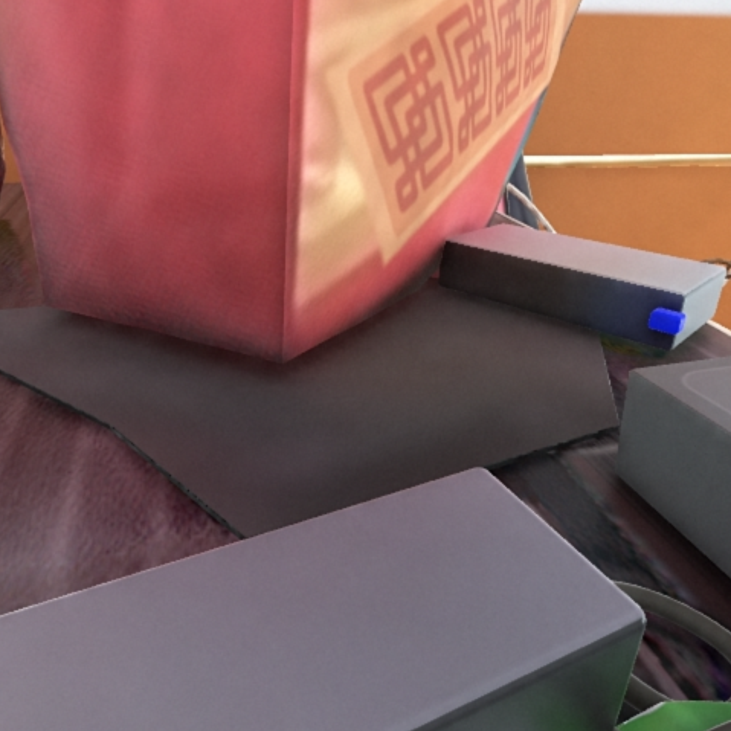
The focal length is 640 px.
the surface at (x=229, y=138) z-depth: 0.245 m
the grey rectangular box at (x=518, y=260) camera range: 0.357 m
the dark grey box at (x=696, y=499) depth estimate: 0.194 m
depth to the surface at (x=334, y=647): 0.106 m
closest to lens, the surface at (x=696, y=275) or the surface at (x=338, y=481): the surface at (x=338, y=481)
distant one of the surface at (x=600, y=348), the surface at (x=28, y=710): the surface at (x=600, y=348)
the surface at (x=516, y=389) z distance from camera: 0.284 m
